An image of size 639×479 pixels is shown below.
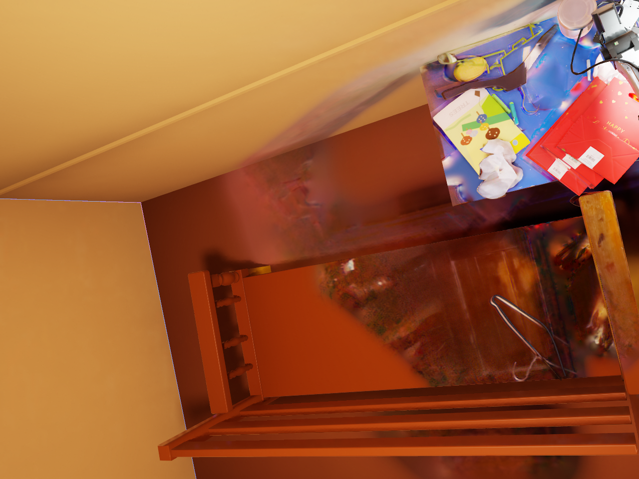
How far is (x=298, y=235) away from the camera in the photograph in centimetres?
265.9

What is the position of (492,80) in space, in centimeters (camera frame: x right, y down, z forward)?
(55.2, -50.8, 174.5)

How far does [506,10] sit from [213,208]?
178.4 centimetres

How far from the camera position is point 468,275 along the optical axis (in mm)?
2040

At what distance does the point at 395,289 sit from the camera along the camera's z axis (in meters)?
2.168

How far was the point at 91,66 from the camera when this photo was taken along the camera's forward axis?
1.335m

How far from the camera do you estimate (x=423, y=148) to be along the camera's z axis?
236.9 cm

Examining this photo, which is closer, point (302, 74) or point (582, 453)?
point (582, 453)

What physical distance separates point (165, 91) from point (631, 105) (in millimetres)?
1333

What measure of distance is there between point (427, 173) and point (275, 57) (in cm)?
105.6

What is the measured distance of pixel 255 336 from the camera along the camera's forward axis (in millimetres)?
2471

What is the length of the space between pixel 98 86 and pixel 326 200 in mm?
1307

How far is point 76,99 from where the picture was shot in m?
1.507

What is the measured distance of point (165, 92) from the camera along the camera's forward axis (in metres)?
1.600

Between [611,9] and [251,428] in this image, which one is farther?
[251,428]

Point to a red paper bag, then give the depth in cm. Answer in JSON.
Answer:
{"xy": [596, 149], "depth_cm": 158.5}

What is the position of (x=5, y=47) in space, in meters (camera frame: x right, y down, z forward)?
(-0.669, -0.410, 1.164)

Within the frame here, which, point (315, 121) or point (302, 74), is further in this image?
point (315, 121)
